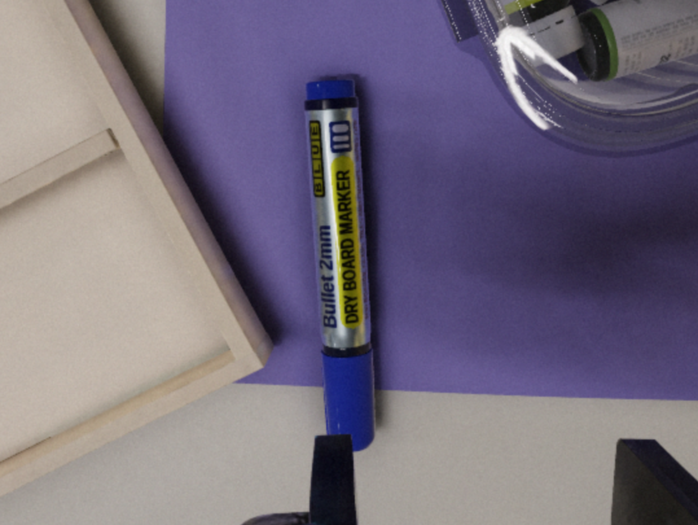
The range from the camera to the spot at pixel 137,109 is 10.7 inches.
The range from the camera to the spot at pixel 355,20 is 11.1 inches.
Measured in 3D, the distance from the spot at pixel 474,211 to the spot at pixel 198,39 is 4.5 inches.
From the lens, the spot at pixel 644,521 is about 5.8 inches away.
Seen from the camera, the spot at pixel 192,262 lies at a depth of 10.5 inches.
